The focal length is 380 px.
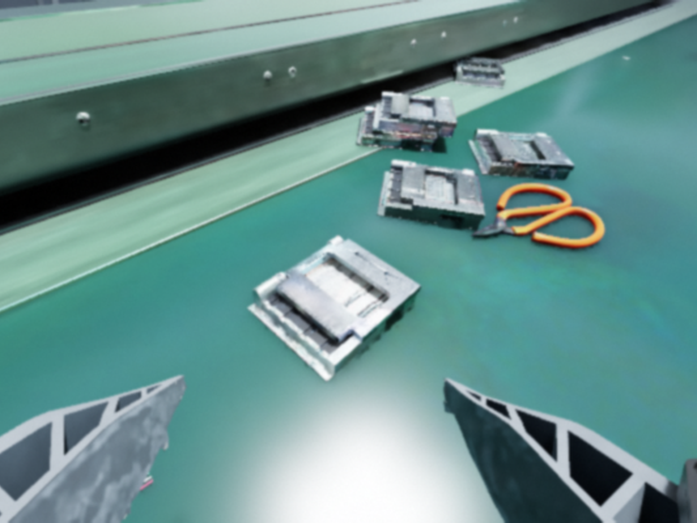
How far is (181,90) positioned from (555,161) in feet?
1.208

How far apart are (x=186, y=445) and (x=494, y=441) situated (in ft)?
0.522

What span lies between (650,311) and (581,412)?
0.374 feet

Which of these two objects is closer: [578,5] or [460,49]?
[460,49]

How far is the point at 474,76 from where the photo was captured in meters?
0.609

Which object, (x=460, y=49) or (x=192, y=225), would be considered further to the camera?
(x=460, y=49)

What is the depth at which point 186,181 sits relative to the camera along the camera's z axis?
35.8 cm

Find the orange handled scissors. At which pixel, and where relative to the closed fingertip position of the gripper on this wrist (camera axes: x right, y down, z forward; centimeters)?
[564,198], offset (21.3, -10.5, 24.7)

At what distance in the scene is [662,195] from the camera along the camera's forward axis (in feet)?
1.306

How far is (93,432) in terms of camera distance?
7.3cm

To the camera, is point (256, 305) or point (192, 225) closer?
point (256, 305)

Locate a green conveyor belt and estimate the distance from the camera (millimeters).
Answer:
(16, 76), 291 millimeters

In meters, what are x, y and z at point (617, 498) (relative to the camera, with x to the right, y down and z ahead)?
(0.044, 0.039, 0.064)

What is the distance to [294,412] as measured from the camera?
204mm

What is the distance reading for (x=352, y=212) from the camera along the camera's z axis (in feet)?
1.111

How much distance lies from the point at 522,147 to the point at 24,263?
18.88 inches

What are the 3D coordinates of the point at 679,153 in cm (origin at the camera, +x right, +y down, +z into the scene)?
(39.1, -12.8, 47.1)

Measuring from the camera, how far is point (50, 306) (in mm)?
240

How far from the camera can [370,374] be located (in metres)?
0.225
